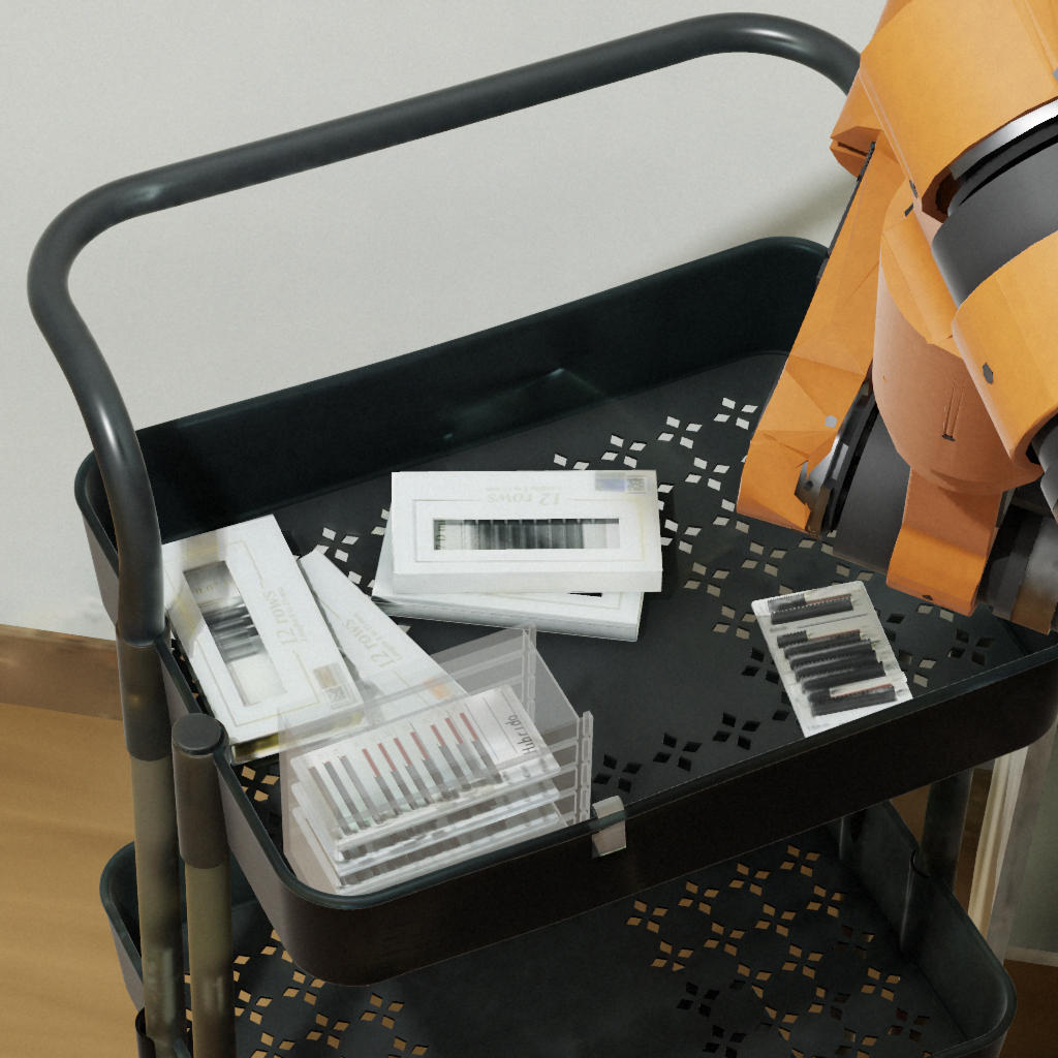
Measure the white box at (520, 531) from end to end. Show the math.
Physical span: about 11.7 cm
Opposite edges: (391, 533), (660, 530)
Span in the image = sqrt((660 - 391)^2 + (533 - 530)^2) = 269 px
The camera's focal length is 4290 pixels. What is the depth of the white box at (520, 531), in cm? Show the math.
Distance = focal length * physical span / span in the image = 4290 * 11.7 / 269 = 186.6 cm
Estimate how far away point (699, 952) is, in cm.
209.8
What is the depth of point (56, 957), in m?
2.566
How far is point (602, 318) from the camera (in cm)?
192.4
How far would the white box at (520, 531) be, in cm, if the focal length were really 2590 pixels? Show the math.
Distance = focal length * physical span / span in the image = 2590 * 11.7 / 269 = 112.7 cm
